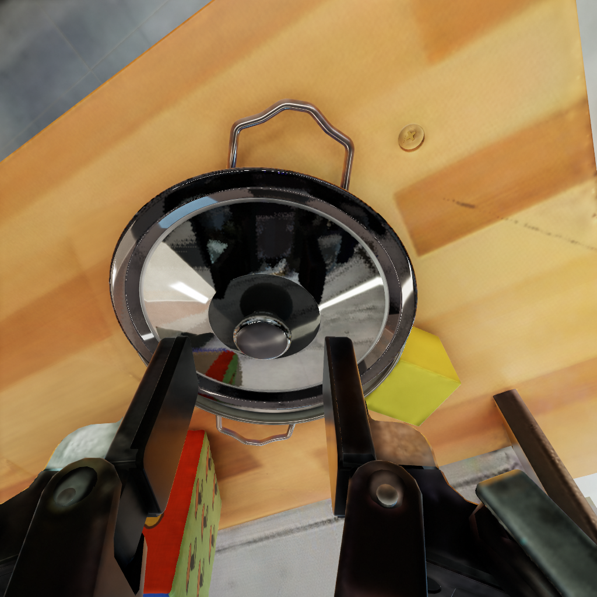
1. the small yellow block at (410,382) or the point at (185,104) nearer to camera
The point at (185,104)
2. the point at (127,460) or the point at (138,176) nearer to camera
The point at (127,460)
3. the point at (266,199) or the point at (41,150) nearer to camera
The point at (266,199)
4. the point at (427,474) or the point at (313,371) nearer to camera
The point at (427,474)
5. Roughly how far is the small yellow block at (410,382) from the point at (41,150) in the actual scene? Measure in inches.
About 6 inches
6. Can you estimate how far the point at (266,199) is from the point at (313,371)? Measure in inches.
About 3 inches
7. How far is the point at (138,176) located from the point at (127,460)? Measure in inches.
About 4 inches
